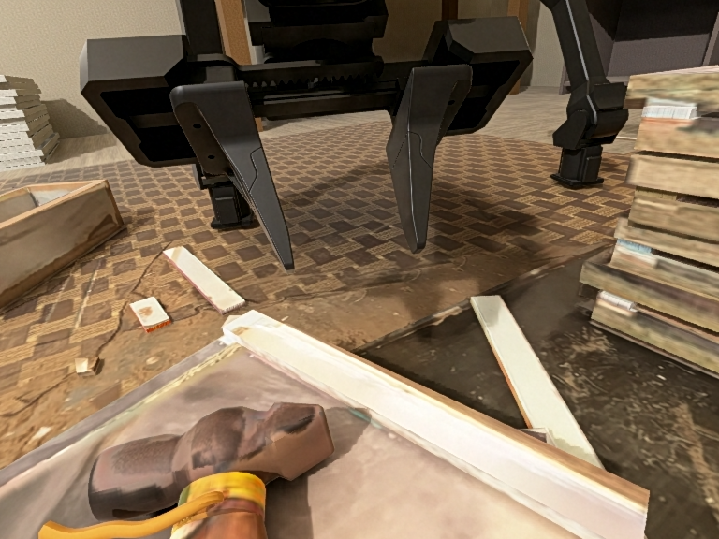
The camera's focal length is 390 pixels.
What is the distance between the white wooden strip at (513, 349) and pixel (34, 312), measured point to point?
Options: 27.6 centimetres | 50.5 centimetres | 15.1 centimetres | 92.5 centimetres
50.5 centimetres

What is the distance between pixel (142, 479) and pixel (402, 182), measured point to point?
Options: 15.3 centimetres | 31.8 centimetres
15.3 centimetres

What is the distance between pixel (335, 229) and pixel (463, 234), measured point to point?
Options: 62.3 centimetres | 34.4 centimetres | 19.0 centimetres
19.0 centimetres

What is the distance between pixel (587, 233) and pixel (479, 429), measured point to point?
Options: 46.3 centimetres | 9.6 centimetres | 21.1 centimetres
46.3 centimetres

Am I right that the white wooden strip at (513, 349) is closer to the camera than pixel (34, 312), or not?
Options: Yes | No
Yes

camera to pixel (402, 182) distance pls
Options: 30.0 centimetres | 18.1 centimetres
18.1 centimetres

